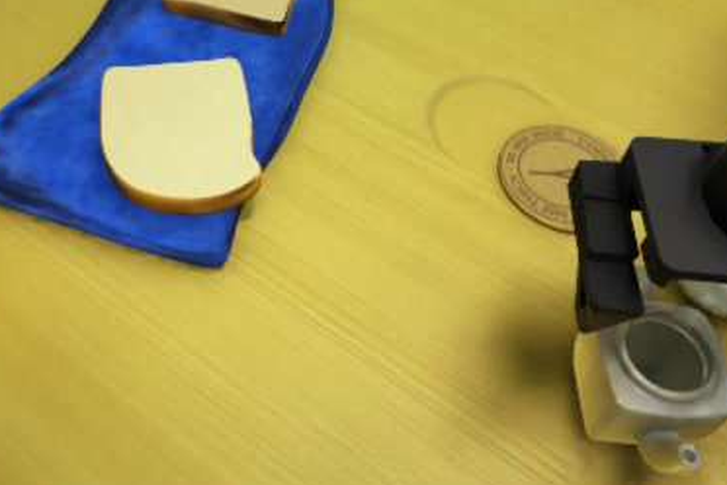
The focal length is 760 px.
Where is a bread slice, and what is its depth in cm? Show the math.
Pixel: (180, 169)
Opposite edges: (101, 145), (251, 134)
Span in pixels = √((251 − 101)² + (145 − 134)²) = 150 px
Physical span ≈ 9.6 cm
Distance from the camera = focal length × physical span / span in pixels = 760 × 9.6 / 150 = 48.6 cm
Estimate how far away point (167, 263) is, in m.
0.477
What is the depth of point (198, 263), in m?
0.468
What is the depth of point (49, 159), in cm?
49.3
